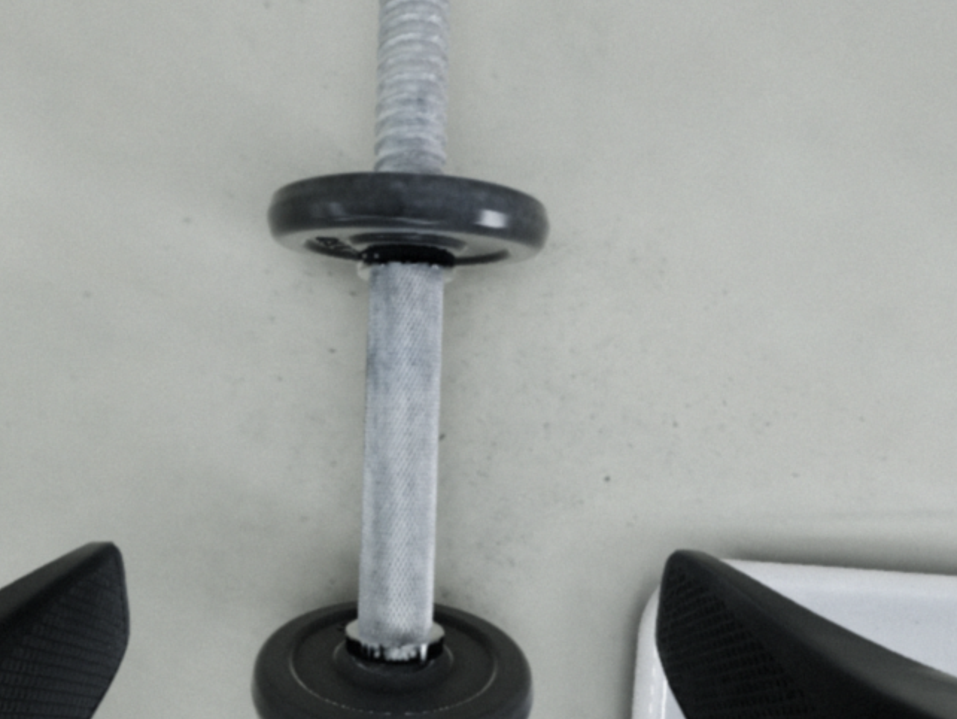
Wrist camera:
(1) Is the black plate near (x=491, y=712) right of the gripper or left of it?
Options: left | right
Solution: right
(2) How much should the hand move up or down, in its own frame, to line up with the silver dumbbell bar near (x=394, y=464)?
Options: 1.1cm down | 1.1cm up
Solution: 1.1cm down
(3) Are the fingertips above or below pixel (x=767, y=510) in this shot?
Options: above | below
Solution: below
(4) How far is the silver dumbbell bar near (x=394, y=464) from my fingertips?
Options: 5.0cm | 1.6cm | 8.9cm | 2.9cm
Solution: 8.9cm
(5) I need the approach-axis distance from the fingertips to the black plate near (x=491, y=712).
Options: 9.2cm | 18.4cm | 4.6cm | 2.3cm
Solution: 4.6cm
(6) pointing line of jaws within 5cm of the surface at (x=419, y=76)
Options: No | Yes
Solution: No
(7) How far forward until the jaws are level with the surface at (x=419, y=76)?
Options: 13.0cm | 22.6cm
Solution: 13.0cm
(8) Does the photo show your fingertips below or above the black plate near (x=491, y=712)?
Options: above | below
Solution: above
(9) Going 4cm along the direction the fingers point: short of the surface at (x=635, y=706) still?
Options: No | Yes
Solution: Yes
